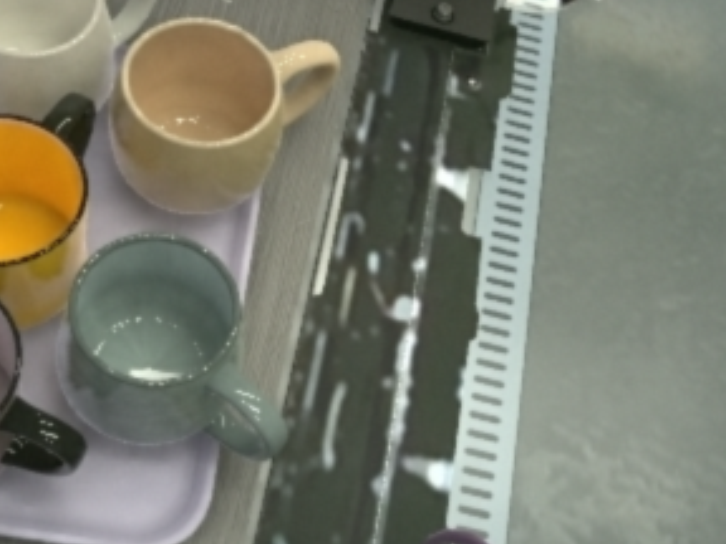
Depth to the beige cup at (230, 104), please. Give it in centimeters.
65.0 cm
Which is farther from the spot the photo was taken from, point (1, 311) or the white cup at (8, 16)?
the white cup at (8, 16)
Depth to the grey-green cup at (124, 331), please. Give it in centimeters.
58.4 cm
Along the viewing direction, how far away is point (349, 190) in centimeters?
66.8 cm
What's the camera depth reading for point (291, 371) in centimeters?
61.8 cm
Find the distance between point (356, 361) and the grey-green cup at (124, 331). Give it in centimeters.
13.0 cm
